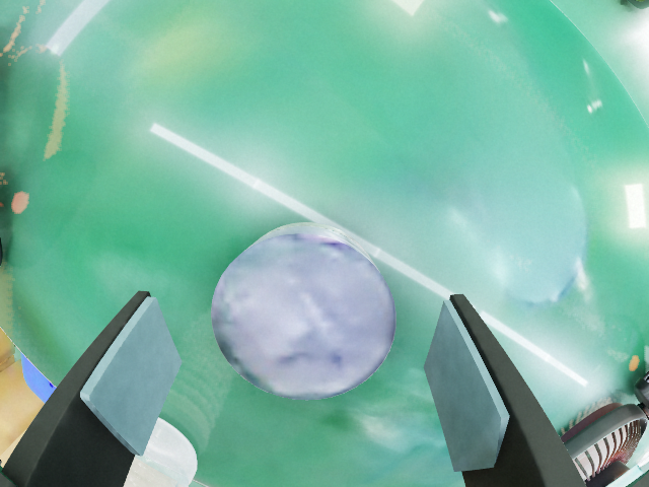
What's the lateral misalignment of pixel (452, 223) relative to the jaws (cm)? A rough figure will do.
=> right: 6 cm
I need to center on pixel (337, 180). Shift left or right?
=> right
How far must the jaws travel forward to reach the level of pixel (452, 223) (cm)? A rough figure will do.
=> 5 cm
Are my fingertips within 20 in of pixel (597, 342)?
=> yes
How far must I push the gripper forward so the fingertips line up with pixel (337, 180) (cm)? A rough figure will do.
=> 6 cm
